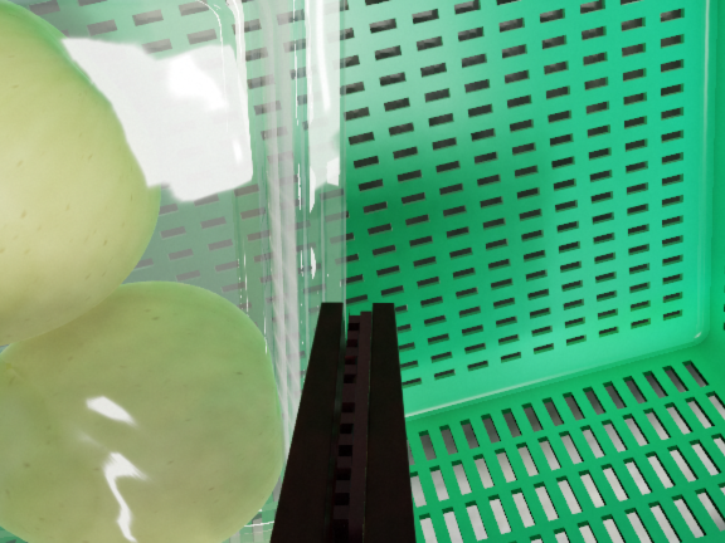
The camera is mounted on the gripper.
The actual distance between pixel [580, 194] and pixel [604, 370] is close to 6.6 cm.
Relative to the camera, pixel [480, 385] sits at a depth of 24.6 cm.
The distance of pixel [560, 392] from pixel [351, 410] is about 15.0 cm.
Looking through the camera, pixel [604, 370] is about 24.8 cm away.
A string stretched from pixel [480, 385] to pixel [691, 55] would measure 12.2 cm.
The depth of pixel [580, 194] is 22.1 cm.
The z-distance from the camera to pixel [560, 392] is 24.4 cm.
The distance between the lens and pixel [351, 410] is 11.2 cm.
